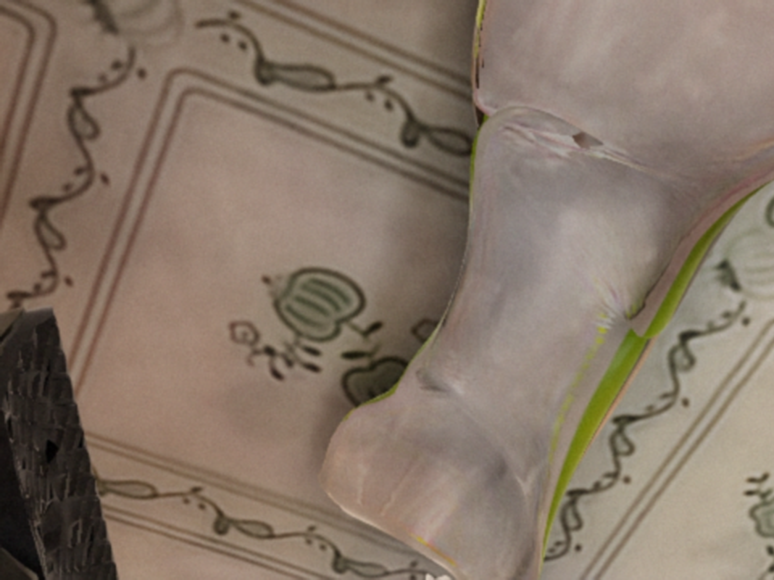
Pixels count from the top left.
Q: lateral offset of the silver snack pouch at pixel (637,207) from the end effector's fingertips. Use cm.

right: 1.6

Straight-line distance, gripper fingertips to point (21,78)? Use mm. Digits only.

87

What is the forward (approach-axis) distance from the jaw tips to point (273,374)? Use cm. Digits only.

4.8

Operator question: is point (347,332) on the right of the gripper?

no

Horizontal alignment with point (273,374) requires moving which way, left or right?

left

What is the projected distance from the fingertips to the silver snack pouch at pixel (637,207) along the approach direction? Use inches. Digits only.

1.0

